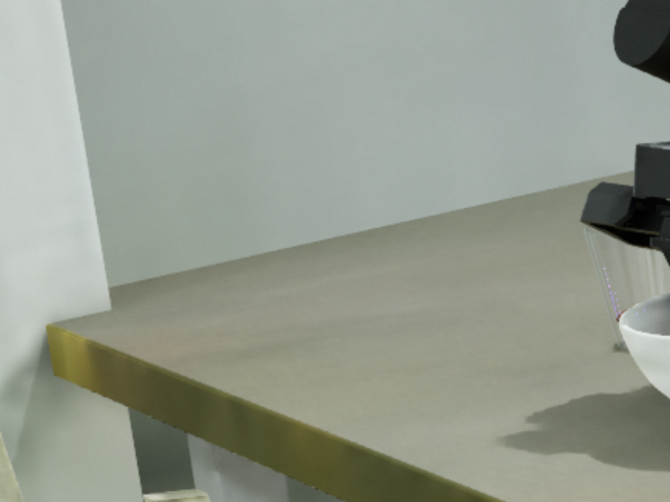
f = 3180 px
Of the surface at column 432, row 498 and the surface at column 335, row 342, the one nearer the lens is the surface at column 432, row 498.
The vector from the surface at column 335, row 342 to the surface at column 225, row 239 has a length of 1.08 m.
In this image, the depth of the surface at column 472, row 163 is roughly 3.48 m.
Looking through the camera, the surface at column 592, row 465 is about 1.85 m away.
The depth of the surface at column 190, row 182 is 3.34 m.
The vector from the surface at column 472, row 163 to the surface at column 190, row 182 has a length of 0.33 m.
